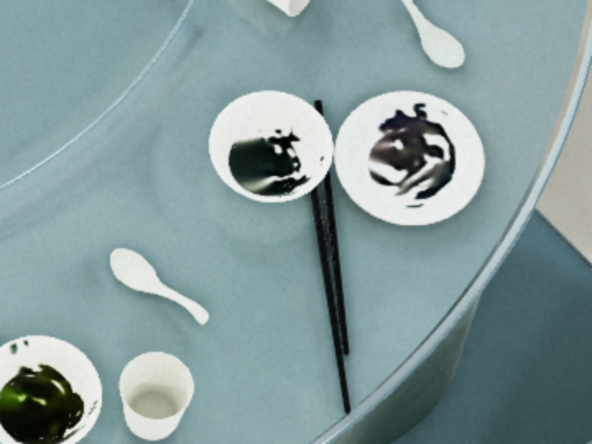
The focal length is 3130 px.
The white plate is roughly 0.14 meters across.
To fit around the white cup near (153, 410), the fingers should spread 0.07 meters.
The real-world distance between the black chopsticks near (316, 212) and the white plate near (438, 175) is approximately 0.13 meters.
